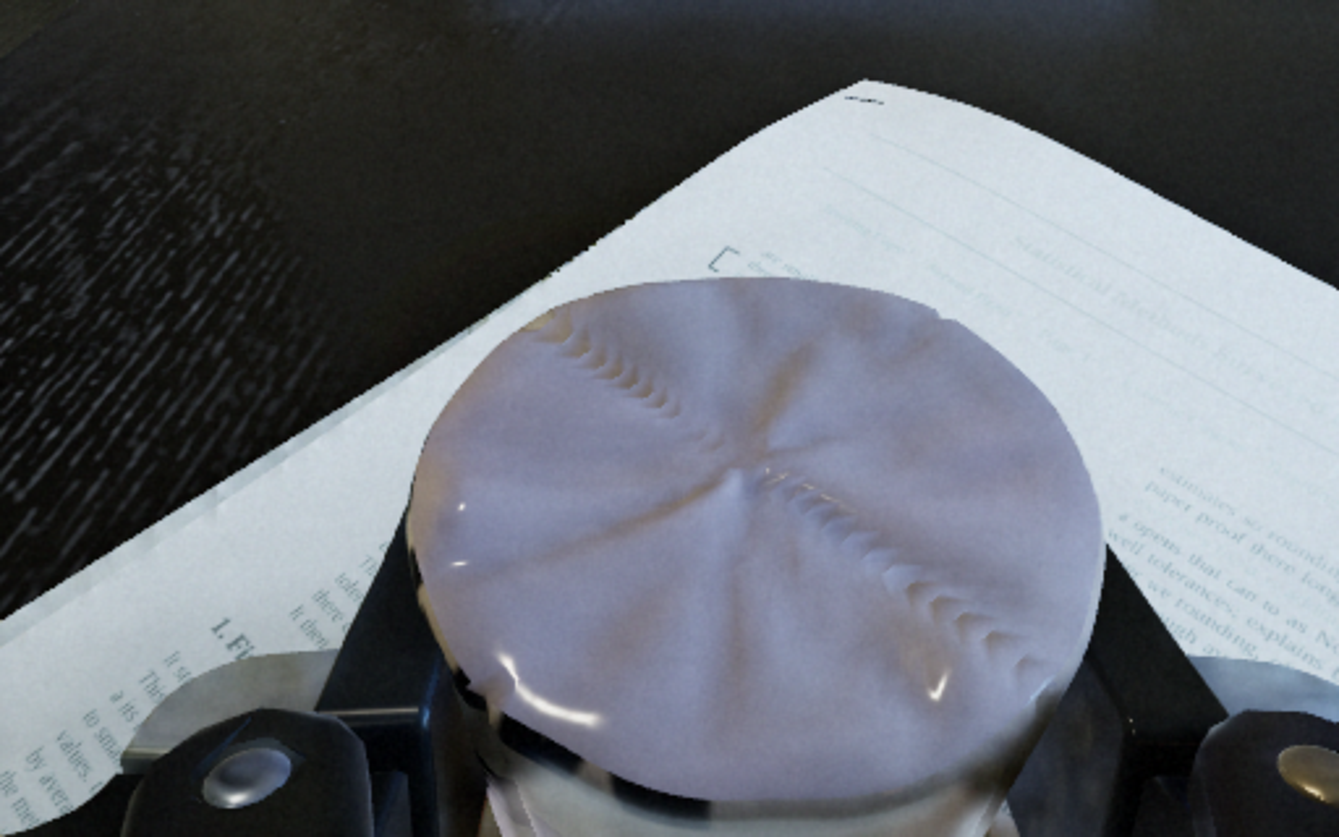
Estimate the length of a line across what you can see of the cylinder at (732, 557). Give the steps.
Real size: about 4.7 cm
Opposite edges: (407, 557), (1106, 557)
Size in the image = 1106 - 407 = 699 px
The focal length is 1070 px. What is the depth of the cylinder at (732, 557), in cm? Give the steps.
Depth = focal length * real size / size in the image = 1070 * 4.7 / 699 = 7.2 cm
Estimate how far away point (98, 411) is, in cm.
20.0
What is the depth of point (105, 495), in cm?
18.7
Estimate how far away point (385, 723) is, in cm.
6.5
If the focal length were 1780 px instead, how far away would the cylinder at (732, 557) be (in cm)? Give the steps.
Depth = focal length * real size / size in the image = 1780 * 4.7 / 699 = 12.0 cm
